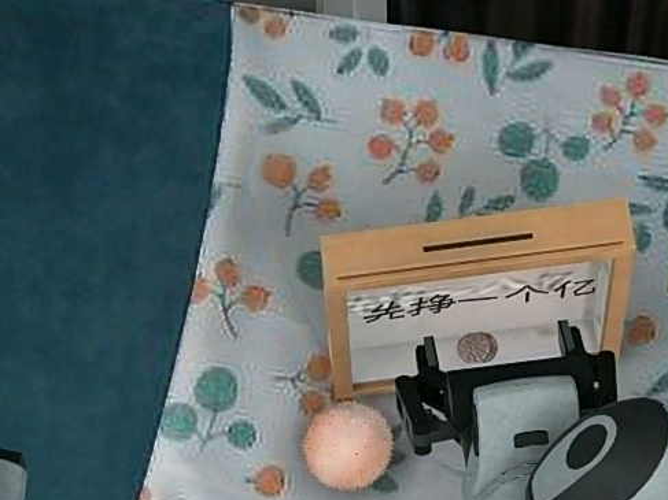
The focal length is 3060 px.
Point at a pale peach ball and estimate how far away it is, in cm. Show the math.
Location: (343, 459)
Edge pixels: (306, 431), (390, 460)
Size in the image = √((390 - 306)² + (460 - 431)²) = 89 px
Real size ≈ 6.7 cm
Depth = focal length · real size / size in the image = 3060 · 6.7 / 89 = 230.4 cm
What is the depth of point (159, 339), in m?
2.343
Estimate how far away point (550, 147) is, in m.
2.409
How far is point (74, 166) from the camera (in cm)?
239.2
